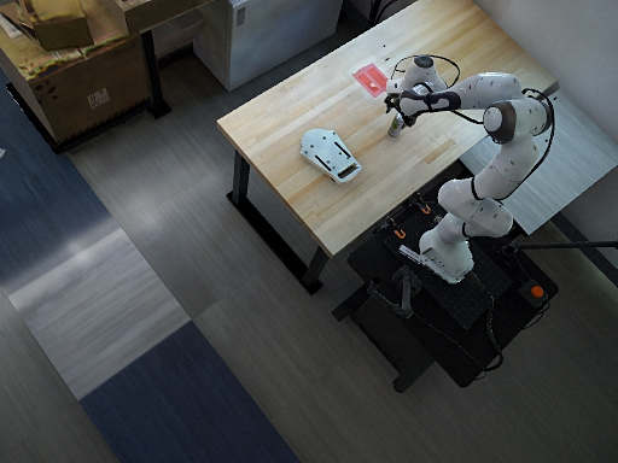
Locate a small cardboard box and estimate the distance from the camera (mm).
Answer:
(51,15), 2260 mm

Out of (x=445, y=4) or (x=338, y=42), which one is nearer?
(x=445, y=4)

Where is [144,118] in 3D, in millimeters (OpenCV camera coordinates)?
(-927, -635, 3027)

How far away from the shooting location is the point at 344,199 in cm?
218.1

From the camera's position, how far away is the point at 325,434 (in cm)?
251.2

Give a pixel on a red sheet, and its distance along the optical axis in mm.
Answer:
(367, 76), 2450 mm

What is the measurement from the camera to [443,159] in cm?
233.6

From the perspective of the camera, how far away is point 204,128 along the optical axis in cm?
306.4

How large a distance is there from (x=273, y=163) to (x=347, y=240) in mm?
439

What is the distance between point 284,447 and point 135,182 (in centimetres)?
154.5

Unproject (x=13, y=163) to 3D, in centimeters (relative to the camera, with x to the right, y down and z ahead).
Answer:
(-153.6, -35.5, 279.9)

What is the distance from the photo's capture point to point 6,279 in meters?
2.56

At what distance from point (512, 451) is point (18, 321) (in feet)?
7.97

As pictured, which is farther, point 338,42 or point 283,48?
point 338,42

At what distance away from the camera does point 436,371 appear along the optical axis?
2714 millimetres

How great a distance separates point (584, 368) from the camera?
9.344 ft

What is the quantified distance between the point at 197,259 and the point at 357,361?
0.96 metres

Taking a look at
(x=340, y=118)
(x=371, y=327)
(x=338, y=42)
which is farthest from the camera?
(x=338, y=42)

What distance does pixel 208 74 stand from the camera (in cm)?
321.6
